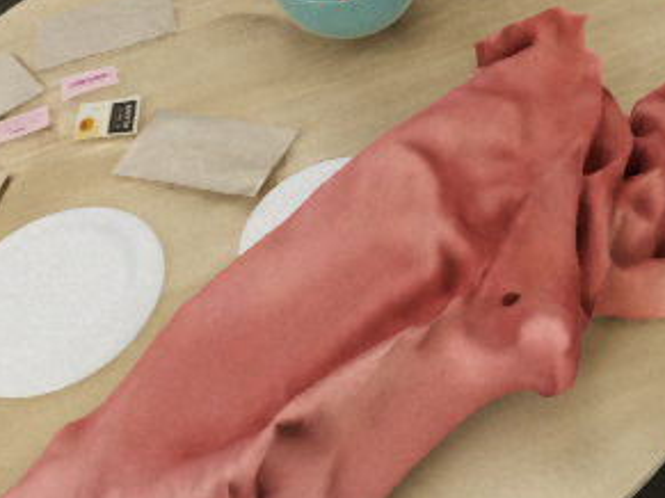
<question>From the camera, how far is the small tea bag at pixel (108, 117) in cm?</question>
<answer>70.9 cm</answer>
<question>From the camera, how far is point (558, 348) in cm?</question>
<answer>36.6 cm</answer>
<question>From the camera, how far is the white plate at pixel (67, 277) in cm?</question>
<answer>58.3 cm</answer>
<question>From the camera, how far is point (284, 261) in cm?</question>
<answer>49.1 cm</answer>
